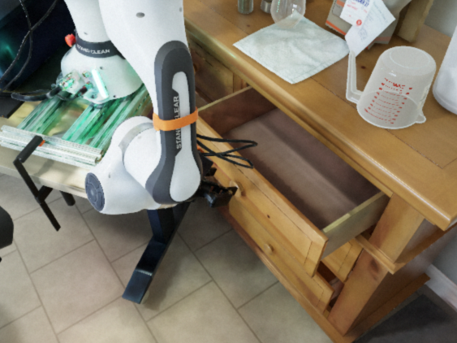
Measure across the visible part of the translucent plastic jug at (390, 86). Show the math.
Physical size ≈ 16.0 cm
Edge pixels: (346, 83), (429, 89)
Apparent size = √((429 - 346)² + (89 - 83)²) = 83 px
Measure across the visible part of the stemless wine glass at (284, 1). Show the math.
Physical size ≈ 8.3 cm
Edge pixels: (271, 1), (305, 1)
Apparent size = 305 - 271 = 34 px
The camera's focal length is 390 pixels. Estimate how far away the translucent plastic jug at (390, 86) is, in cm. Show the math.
Depth = focal length · physical size / apparent size = 390 · 16.0 / 83 = 75.2 cm
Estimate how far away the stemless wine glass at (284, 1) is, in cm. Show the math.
Depth = focal length · physical size / apparent size = 390 · 8.3 / 34 = 95.2 cm
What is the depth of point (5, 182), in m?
1.93
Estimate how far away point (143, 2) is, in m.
0.48
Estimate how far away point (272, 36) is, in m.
1.03
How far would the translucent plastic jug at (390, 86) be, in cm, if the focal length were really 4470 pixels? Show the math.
Depth = focal length · physical size / apparent size = 4470 · 16.0 / 83 = 861.7 cm
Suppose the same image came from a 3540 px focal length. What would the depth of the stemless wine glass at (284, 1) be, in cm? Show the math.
Depth = focal length · physical size / apparent size = 3540 · 8.3 / 34 = 864.2 cm
